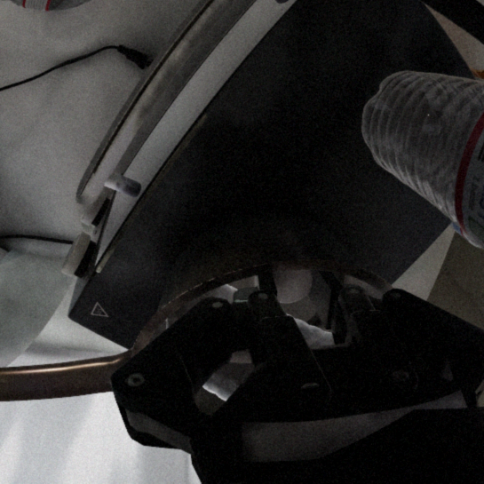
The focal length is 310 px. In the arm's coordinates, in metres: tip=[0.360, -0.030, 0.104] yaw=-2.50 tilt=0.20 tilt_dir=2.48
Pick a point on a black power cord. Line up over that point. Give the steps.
Black power cord: at (145, 58)
Spot straight below the gripper: (274, 241)
Offset right in the image ~ -0.107 m
Offset up in the image ~ 0.129 m
Image right, in the arm's axes = (cos(yaw), sin(yaw)) = (cos(-2.50), sin(-2.50)) = (-0.801, -0.598)
Image up, in the arm's axes = (-sin(yaw), cos(yaw)) = (0.598, -0.801)
Move = offset right * image right + offset up * image up = -0.107 * (-0.801, -0.598) + 0.129 * (0.598, -0.801) = (0.163, -0.039) m
Goal = tip + move = (0.360, -0.030) + (0.163, -0.039) = (0.523, -0.069) m
Distance to move = sqrt(0.163**2 + (-0.039)**2) = 0.168 m
Lined up before the move (within 0.02 m)? 0.168 >= 0.02, so no
